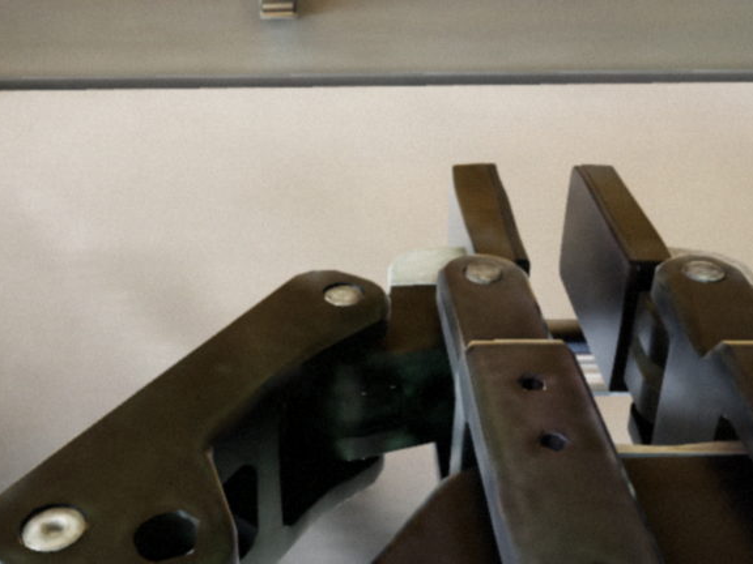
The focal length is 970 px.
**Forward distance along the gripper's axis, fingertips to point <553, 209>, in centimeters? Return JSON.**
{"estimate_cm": 6.3}

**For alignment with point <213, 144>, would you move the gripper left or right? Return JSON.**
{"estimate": "left"}

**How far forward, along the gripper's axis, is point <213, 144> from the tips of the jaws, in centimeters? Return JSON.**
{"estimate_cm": 8.6}

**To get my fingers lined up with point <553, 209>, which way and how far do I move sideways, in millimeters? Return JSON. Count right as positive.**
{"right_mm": 20}

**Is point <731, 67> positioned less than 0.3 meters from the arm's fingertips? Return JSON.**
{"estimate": true}

